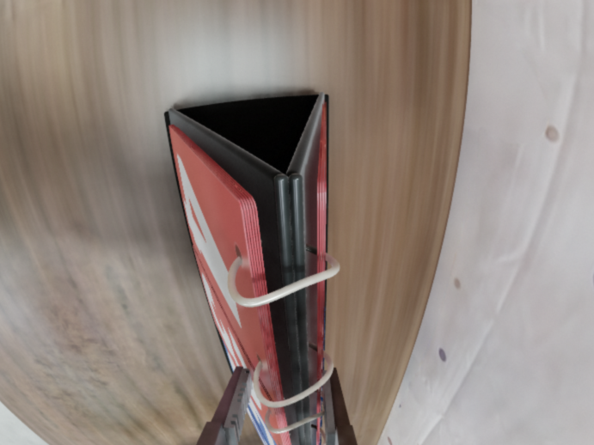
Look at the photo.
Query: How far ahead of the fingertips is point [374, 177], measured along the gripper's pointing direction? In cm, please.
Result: Approximately 13 cm.
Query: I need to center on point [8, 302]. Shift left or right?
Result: I'm going with left.
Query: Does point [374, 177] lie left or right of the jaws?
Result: Right!
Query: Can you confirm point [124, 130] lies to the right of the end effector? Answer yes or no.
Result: No
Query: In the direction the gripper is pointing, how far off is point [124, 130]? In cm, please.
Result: Around 6 cm forward.
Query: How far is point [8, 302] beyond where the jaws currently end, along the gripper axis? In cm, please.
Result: Roughly 6 cm.
